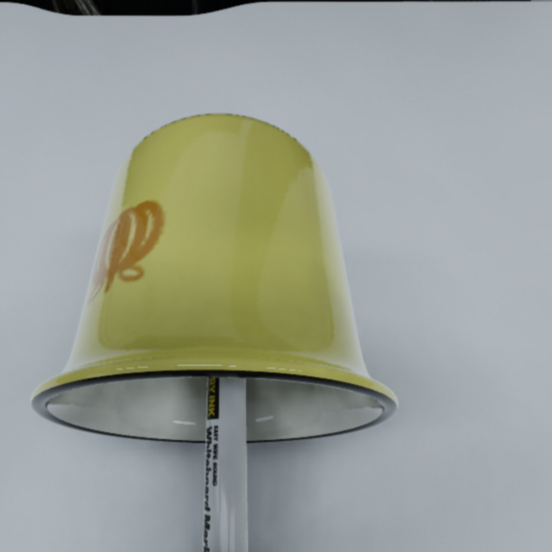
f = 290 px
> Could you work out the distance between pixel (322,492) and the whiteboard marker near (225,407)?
61 mm
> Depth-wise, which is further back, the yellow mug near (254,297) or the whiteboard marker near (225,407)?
the whiteboard marker
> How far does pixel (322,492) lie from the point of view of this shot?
112 mm
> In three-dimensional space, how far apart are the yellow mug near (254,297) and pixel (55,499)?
128 mm
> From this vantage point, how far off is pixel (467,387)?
151 mm
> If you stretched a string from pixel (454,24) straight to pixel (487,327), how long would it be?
332 mm
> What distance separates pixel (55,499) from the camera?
92 mm
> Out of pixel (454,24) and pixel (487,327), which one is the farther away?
pixel (454,24)
